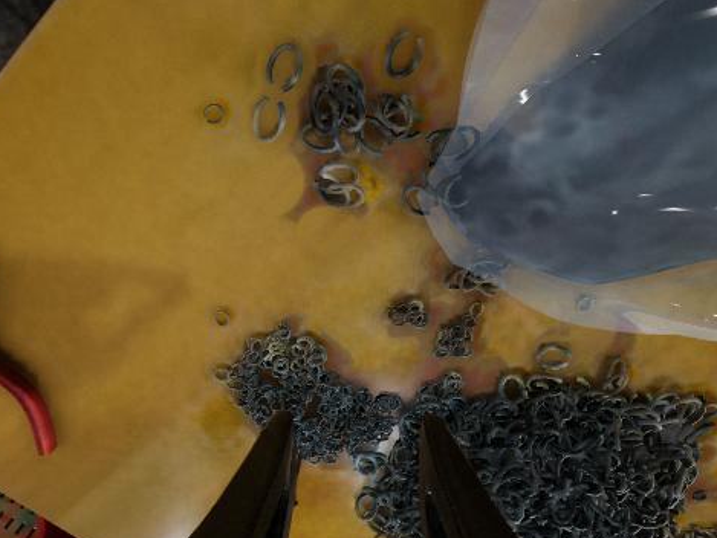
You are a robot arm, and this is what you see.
I wonder if the spot at (404, 404) is further away from the camera than the spot at (236, 32). Write 1 for yes and 0 for no.
1
Which one is more distant from the lens: the spot at (308, 529) or the spot at (314, 29)?
The spot at (308, 529), by depth.
Is the spot at (407, 127) at less than 30 cm from the camera? Write 1 for yes and 0 for no.
1
Depth of the spot at (515, 303) from the viewer?
Roughly 20.8 cm from the viewpoint.
Distance of the spot at (314, 29) relative to the spot at (404, 404)?
roughly 19.2 cm
What's the z-distance of the spot at (95, 3) from the camera?
Depth: 15.0 cm.
